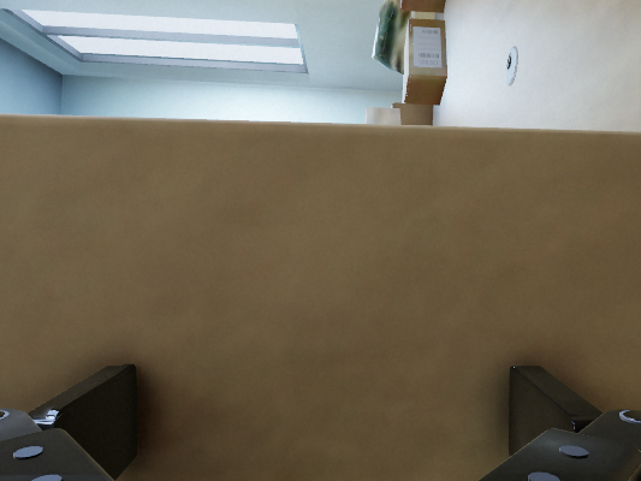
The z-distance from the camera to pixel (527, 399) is 115 mm.
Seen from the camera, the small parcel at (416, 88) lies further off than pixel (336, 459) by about 1276 mm.
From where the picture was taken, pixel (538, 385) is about 111 mm away.
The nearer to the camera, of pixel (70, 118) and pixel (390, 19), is pixel (70, 118).
